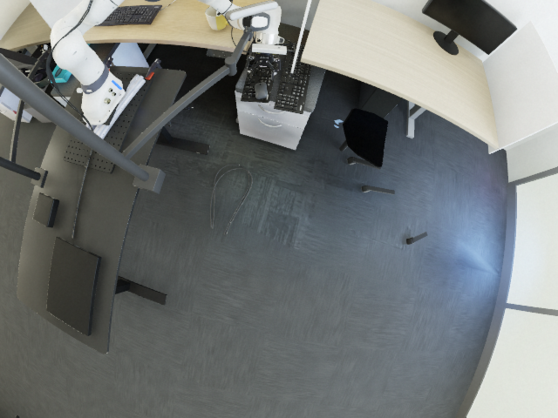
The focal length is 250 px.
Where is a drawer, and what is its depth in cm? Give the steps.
Position in the image: (289, 136)
Endpoints: (238, 121), (299, 139)
Size in the image = √((299 - 238)² + (139 - 121)²) = 64 px
True size ≈ 38.3 cm
Distance = focal length × true size / size in the image = 250 × 38.3 / 64 = 149.6 cm
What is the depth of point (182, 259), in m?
1.467
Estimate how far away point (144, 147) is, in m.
0.826
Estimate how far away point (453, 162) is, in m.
1.767
